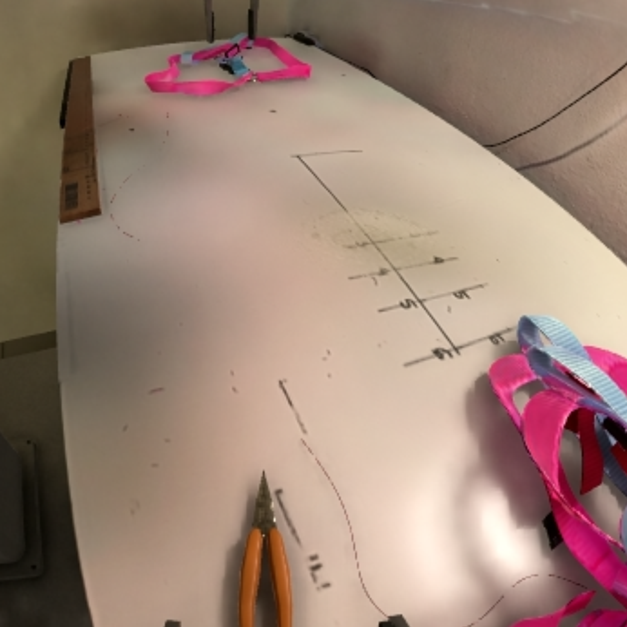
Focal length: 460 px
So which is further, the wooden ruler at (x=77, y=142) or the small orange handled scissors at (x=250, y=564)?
the wooden ruler
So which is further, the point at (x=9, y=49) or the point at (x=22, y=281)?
the point at (x=22, y=281)
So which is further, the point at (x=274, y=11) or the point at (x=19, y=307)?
the point at (x=19, y=307)
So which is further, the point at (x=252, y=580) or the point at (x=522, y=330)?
the point at (x=522, y=330)
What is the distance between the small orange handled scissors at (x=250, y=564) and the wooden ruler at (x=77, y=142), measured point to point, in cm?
42.1 centimeters
